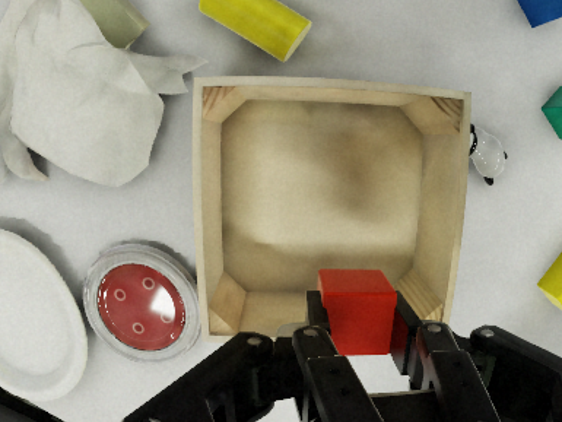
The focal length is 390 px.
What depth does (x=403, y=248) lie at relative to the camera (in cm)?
24.3

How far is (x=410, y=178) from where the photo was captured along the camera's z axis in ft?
0.770

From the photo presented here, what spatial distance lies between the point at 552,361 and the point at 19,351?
1.181ft

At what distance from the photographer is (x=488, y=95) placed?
8.86 inches

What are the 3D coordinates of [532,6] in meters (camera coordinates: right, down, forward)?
(0.168, -0.141, 0.199)

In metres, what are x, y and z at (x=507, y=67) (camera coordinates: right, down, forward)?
(0.152, -0.099, 0.221)

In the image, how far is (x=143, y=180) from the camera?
0.240 metres

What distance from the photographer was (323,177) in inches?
9.28

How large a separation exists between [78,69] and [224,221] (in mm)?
128

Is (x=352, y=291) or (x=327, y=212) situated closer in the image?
(x=352, y=291)

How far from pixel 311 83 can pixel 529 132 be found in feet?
0.555

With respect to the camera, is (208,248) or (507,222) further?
(507,222)

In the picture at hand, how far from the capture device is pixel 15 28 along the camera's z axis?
20.5 centimetres

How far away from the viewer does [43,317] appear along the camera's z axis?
25.8 cm

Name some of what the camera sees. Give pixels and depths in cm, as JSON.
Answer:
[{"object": "white tissue", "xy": [76, 117], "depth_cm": 20.0}, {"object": "red cube", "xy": [356, 310], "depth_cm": 14.7}]

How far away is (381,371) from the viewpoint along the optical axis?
0.264m

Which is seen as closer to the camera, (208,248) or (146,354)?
(208,248)

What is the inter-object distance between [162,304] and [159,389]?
3.10 inches
